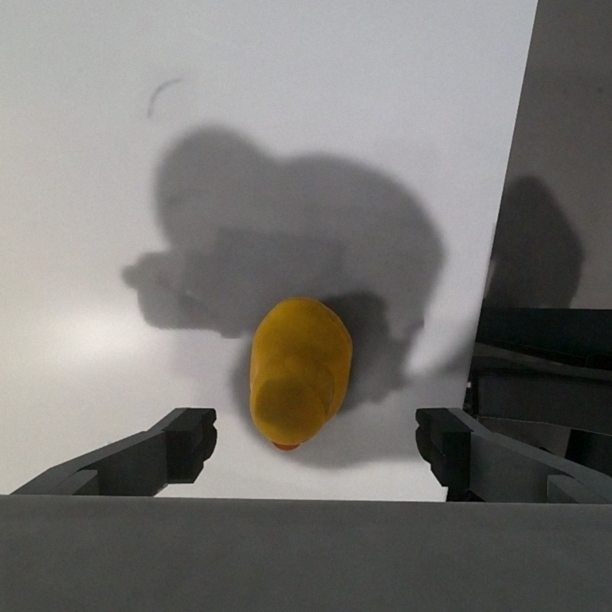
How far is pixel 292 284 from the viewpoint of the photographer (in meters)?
0.166

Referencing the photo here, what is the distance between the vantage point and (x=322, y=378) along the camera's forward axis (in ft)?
0.376

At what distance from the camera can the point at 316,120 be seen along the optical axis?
0.164 metres

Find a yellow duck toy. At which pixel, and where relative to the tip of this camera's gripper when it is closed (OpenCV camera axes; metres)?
(298, 387), offset (-0.007, -0.008, 0.016)

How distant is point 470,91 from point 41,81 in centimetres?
34.7

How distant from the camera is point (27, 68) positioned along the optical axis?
7.27 inches

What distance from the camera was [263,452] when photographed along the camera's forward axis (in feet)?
0.553

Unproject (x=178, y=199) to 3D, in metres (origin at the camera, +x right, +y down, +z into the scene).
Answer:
(-0.103, -0.086, 0.174)

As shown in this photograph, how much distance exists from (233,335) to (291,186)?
124mm

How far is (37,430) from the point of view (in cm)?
18.6

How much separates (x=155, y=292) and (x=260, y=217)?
10.5 cm

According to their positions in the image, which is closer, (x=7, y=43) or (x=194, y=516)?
(x=194, y=516)

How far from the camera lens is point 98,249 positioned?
0.180 metres

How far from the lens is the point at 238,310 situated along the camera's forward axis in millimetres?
170

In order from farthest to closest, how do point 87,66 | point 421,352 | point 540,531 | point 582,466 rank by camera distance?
point 87,66 > point 421,352 > point 582,466 > point 540,531

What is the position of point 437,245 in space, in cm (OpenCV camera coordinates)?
(9.6, -4.4, 15.7)

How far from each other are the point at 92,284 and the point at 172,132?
14.2 centimetres

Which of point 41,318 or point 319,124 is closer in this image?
point 319,124
